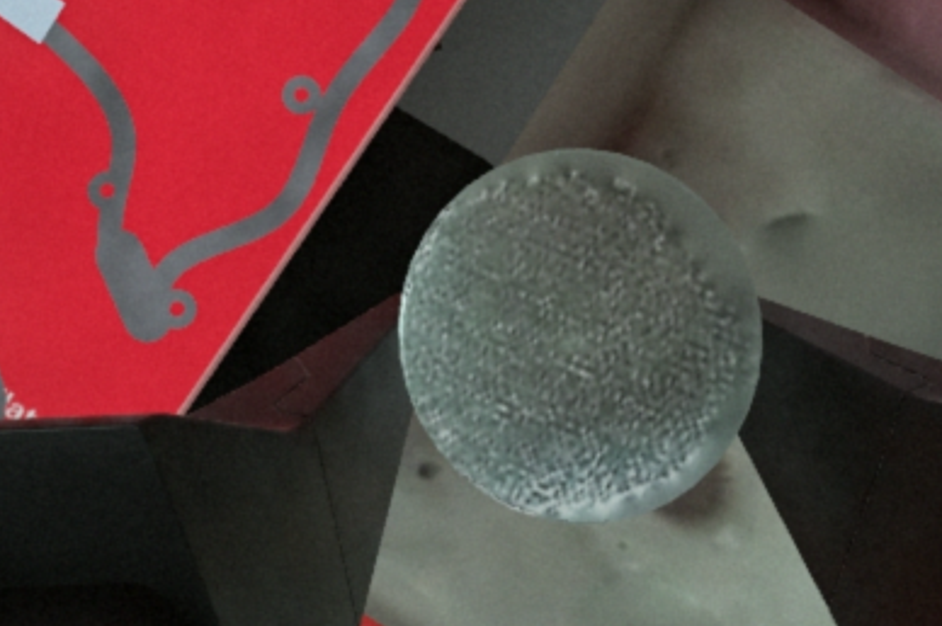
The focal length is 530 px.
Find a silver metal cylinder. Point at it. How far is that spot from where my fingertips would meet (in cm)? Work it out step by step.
Where the fingertips would meet: at (548, 312), depth ≈ 11.2 cm
Silver metal cylinder: at (586, 413), depth ≈ 7.8 cm
Forward = object depth - fingertip depth = 7.8 - 11.2 = -3.4 cm
Right of the fingertips ≈ 0.3 cm
Down from the fingertips ≈ 1.3 cm
Straight-line distance = √(forward² + right² + down²) = √((-3.4)² + 0.3² + 1.3²) = 3.7 cm
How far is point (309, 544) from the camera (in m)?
0.06
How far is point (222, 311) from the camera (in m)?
0.17
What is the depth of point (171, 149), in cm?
17.5
